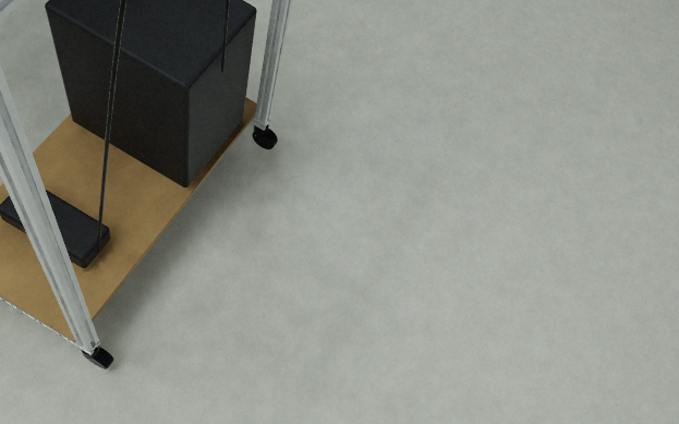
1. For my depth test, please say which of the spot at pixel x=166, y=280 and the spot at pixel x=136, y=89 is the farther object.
The spot at pixel x=166, y=280.
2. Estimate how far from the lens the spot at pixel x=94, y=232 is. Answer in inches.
40.3 in.
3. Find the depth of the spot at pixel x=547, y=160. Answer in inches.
54.2 in.
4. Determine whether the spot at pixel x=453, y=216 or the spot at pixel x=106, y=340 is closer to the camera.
The spot at pixel x=106, y=340.
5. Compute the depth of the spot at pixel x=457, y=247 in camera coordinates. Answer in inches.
49.5 in.
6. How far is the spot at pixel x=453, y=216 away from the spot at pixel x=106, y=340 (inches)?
23.6 in.
